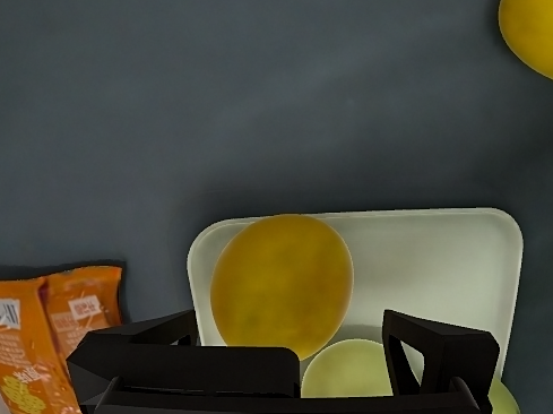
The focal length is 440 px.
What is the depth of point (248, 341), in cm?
21.8
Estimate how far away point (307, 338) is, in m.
0.221
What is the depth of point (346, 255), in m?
0.230
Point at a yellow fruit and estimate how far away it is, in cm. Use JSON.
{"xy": [302, 303], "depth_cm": 21.0}
